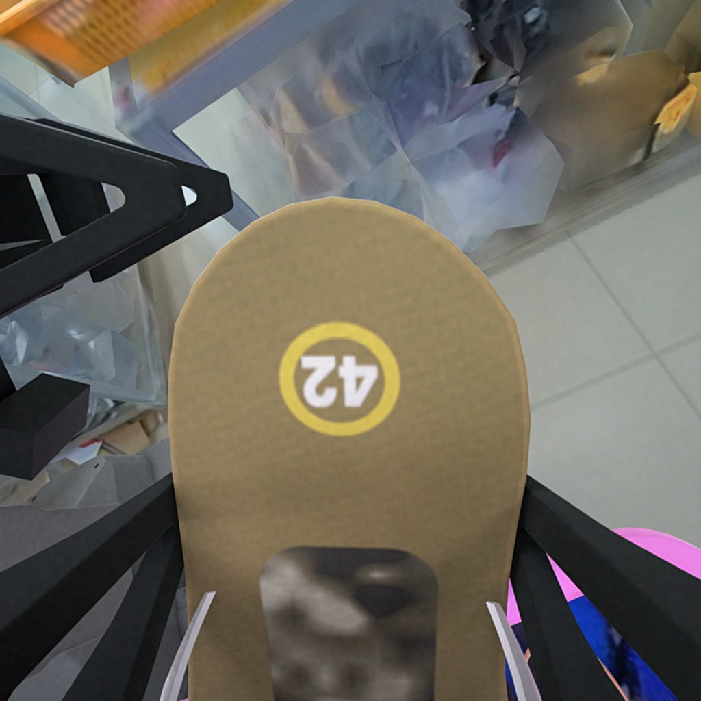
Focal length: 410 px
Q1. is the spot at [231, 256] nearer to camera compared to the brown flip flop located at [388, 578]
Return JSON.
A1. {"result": true}

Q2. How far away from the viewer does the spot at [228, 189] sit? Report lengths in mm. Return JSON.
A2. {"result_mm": 177}

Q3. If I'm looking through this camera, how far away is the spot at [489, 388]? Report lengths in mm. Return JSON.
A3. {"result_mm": 83}

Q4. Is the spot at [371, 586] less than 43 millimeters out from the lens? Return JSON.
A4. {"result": false}

